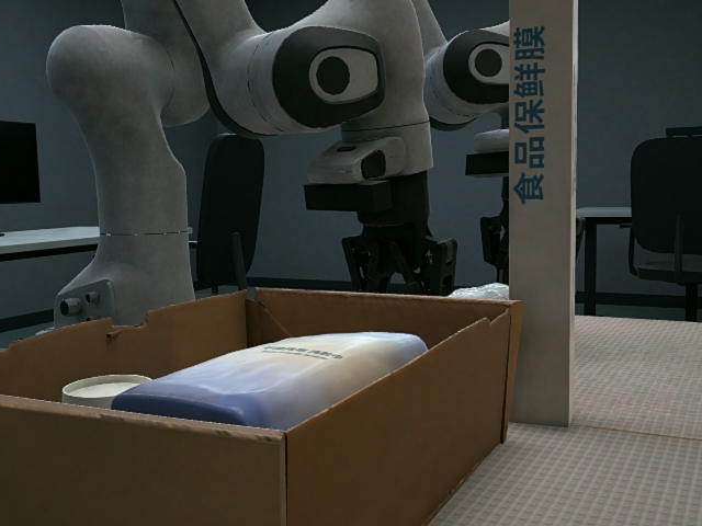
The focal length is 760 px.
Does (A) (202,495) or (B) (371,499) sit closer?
(A) (202,495)

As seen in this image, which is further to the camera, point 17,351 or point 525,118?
point 525,118

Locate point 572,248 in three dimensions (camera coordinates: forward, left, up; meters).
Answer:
(0.632, -0.183, 0.012)

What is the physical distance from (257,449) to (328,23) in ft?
1.57

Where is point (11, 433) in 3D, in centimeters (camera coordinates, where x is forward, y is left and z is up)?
(34.1, 15.2, -7.6)

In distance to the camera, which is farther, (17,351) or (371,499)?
(17,351)

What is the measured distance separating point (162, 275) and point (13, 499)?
1.982ft

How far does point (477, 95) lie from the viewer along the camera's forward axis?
2.882 ft

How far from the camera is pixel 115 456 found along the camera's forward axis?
1.049 ft

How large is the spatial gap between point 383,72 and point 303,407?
391mm

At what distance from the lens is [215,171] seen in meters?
2.64

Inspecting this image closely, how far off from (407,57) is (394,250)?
0.19 m

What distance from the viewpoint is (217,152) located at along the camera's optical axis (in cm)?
263.3

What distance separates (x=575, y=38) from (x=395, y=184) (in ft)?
0.68

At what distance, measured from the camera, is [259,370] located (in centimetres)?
40.9

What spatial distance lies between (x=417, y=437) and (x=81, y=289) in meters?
0.66

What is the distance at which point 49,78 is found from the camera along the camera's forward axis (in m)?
0.86

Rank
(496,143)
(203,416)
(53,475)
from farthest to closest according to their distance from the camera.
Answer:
(496,143) → (203,416) → (53,475)

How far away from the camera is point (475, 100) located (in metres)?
0.88

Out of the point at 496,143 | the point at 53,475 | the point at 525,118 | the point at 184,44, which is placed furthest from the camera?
the point at 184,44

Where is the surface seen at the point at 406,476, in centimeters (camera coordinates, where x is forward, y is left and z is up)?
(42.1, -3.1, -11.8)

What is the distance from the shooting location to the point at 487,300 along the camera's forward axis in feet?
1.98

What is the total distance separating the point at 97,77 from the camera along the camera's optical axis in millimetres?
844
